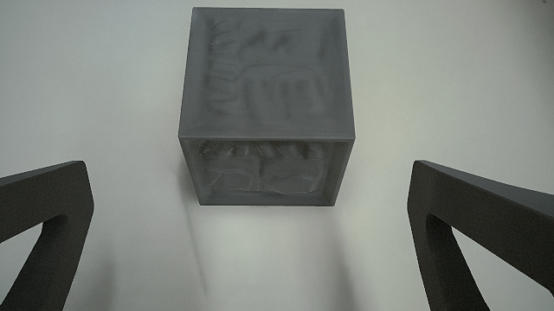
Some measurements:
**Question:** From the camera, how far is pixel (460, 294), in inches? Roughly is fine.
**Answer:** 4 inches

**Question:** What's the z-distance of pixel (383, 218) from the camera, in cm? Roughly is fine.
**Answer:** 19 centimetres

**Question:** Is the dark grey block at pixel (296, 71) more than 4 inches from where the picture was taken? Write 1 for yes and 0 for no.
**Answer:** 1

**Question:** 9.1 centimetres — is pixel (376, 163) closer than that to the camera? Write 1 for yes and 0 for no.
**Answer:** 0

